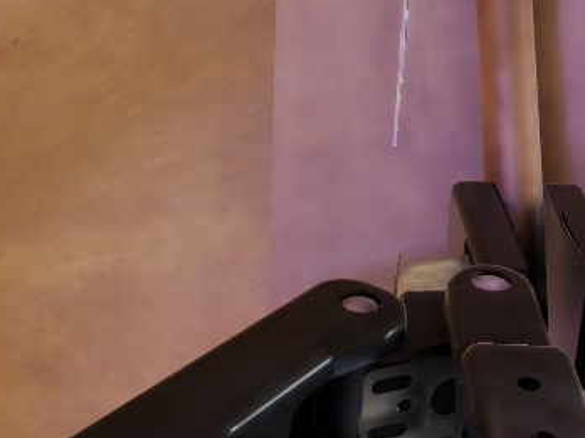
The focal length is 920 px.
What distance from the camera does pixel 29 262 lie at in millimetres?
361

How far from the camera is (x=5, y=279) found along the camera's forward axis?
36.7 cm

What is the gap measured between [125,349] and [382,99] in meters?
0.148

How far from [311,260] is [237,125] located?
0.102 metres

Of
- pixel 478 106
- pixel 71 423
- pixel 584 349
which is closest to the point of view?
pixel 584 349

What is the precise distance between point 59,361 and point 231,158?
0.101 m

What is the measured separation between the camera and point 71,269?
0.346 meters

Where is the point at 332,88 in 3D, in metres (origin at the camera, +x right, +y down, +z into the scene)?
(0.010, -0.033, 0.230)

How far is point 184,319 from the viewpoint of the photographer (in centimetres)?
30.7

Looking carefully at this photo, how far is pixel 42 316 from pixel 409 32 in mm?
196

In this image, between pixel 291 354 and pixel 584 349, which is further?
pixel 584 349

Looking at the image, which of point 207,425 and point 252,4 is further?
point 252,4

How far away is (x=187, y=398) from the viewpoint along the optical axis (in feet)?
0.329

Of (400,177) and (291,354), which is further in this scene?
(400,177)

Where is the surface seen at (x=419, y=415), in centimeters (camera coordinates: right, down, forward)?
(1.7, 2.6, 12.2)

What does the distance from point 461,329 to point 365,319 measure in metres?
0.012

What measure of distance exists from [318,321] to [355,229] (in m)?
0.103

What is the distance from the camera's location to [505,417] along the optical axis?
0.090m

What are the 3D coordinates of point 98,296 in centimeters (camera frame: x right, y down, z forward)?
(-7.0, 2.8, 33.4)

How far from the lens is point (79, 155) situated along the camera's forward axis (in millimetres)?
357

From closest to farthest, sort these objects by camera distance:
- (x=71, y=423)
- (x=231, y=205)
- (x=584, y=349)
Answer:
(x=584, y=349), (x=231, y=205), (x=71, y=423)

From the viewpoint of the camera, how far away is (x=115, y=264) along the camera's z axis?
13.09 inches

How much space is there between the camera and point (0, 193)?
1.251ft
